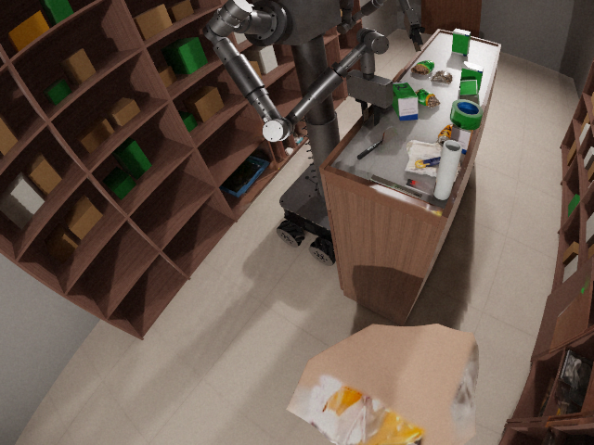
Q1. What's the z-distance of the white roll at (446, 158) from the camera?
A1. 0.65 m.

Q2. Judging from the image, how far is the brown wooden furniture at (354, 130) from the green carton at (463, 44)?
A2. 0.98 m.

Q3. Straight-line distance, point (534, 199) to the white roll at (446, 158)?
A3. 1.84 m.

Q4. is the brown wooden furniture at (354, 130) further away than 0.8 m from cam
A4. Yes.

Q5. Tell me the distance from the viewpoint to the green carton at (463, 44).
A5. 1.23 m.

